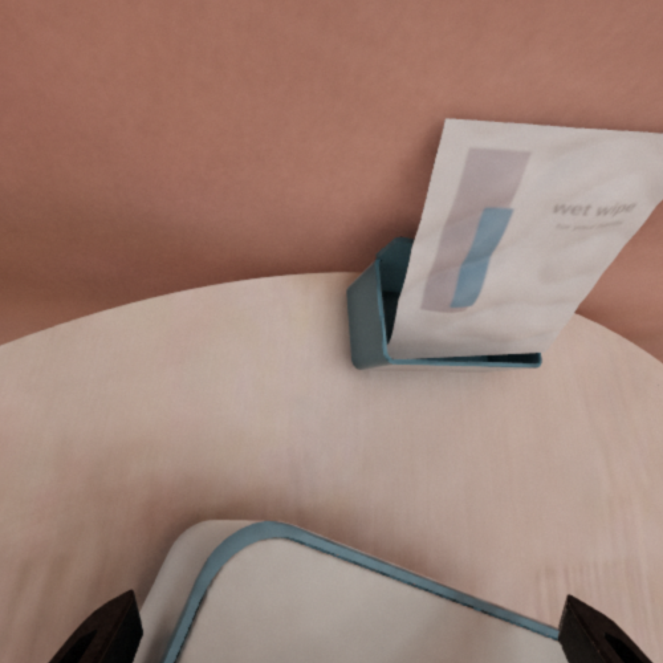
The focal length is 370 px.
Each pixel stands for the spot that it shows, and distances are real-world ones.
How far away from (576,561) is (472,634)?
0.643ft

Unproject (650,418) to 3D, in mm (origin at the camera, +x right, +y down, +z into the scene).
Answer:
(267, 73, 315)

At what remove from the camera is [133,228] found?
0.18 m

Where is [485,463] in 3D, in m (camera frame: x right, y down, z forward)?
(0.095, 0.081, 0.230)

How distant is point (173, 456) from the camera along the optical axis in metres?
0.16

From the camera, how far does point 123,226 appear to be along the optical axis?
0.579 feet

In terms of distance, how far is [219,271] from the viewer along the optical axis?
0.743 feet

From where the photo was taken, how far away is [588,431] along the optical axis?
27.7cm

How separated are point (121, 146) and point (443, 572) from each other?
9.56 inches

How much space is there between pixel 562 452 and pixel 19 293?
38.4 cm

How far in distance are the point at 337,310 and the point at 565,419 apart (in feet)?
0.62

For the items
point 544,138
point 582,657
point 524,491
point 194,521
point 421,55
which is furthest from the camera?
point 524,491

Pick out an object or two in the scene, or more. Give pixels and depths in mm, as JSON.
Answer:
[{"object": "white packet", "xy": [511, 210], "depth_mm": 144}]

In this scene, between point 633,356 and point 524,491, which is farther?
point 633,356

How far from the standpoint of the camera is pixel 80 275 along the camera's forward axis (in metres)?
0.23

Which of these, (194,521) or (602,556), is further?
(602,556)

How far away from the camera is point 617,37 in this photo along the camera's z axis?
100 mm

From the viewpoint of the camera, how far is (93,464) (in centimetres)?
14.8
